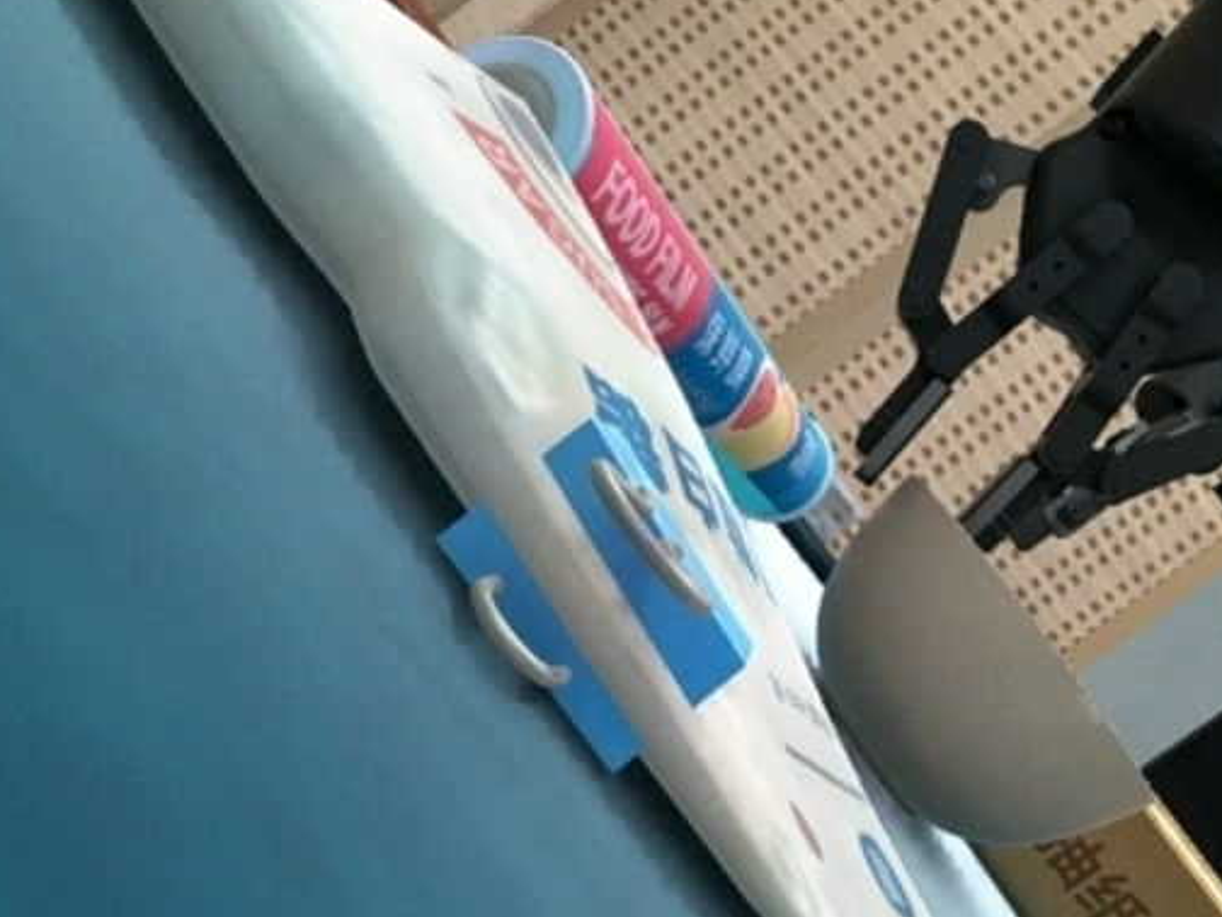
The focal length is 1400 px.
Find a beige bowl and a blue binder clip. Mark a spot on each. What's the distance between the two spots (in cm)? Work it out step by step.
Beige bowl: pixel (920, 709), depth ≈ 37.3 cm
Blue binder clip: pixel (638, 542), depth ≈ 12.9 cm
Difference in the image plane ≈ 7.9 cm
Depth difference = 37.3 − 12.9 = 24.4 cm
Straight-line distance = √(difference in the image plane² + depth difference²) = √(7.9² + 24.4²) = 25.6 cm
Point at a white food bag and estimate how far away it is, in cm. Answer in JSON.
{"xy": [335, 122], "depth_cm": 16.2}
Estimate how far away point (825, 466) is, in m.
0.591
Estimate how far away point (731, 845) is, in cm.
15.2
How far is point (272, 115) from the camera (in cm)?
15.9
